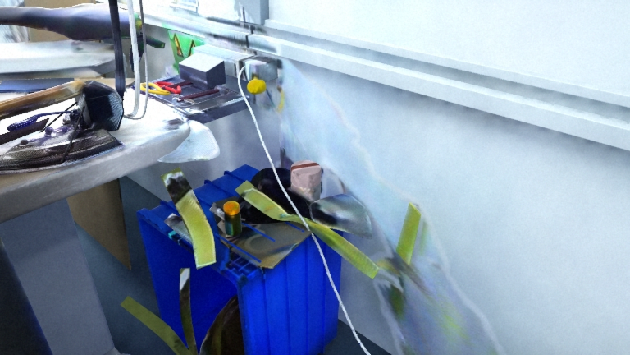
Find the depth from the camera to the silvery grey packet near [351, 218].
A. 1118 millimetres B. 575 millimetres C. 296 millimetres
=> A
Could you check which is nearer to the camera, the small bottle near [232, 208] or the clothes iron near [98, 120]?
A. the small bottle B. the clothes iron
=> B
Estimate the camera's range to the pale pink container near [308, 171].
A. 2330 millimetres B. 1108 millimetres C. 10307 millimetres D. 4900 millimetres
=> B
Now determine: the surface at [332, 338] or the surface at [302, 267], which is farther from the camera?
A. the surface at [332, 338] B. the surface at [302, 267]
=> A
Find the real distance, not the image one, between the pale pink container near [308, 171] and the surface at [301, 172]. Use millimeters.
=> 18 millimetres
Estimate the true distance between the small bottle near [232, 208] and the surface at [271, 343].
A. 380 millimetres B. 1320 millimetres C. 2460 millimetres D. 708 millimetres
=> A
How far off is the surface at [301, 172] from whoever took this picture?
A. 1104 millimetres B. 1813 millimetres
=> A
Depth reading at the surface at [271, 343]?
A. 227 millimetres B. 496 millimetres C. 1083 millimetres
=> C
